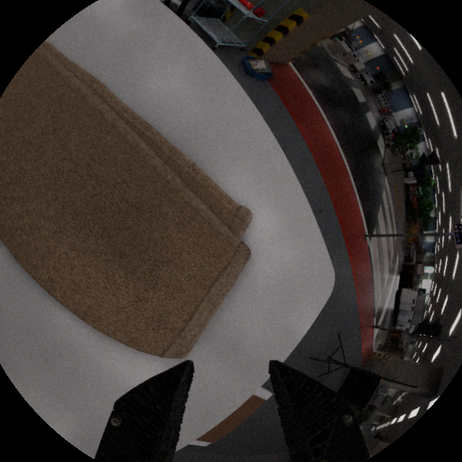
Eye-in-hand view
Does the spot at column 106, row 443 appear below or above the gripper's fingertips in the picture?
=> The spot at column 106, row 443 appears below the gripper's fingertips in the picture.
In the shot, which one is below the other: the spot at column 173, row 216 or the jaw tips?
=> The jaw tips appear below the spot at column 173, row 216 in the shot.
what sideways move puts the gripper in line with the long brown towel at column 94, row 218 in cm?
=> I'd say 10.9 cm to the left.
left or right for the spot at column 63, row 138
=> From what I can see, left.
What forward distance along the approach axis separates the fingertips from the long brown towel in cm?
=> Around 4.6 cm forward.
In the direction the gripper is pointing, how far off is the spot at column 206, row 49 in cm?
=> 17.0 cm along the approach axis.
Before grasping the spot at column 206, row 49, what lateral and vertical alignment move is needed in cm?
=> 3.6 cm to the left and 31.3 cm up in the gripper's frame.
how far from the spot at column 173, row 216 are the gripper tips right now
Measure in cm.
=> roughly 11.9 cm
